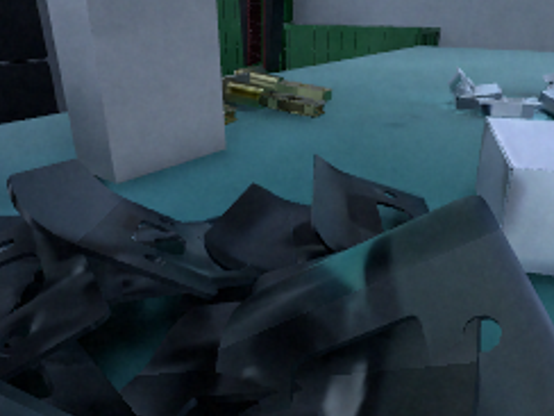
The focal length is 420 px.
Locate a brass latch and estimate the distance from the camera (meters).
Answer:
[262,96], 0.347 meters

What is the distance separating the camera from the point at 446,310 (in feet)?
0.211

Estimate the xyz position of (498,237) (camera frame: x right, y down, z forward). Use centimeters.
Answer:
(3.7, 0.5, 6.6)

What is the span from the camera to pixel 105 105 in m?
0.193

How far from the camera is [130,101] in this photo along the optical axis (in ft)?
0.660

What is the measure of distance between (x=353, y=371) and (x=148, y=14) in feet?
0.601

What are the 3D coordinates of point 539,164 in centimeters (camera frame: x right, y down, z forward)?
(7.8, -1.3, 11.2)

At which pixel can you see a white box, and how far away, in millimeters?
(110,3), 181 millimeters

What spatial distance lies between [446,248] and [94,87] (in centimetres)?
17.2

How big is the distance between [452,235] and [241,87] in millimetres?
309

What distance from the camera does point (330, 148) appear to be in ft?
0.834

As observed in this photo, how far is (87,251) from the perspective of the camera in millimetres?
95

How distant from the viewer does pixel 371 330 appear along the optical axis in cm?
7.1

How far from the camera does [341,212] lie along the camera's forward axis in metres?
0.139

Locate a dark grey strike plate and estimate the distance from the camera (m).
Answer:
(400, 278), 0.073 m

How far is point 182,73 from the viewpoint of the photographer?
0.218 m
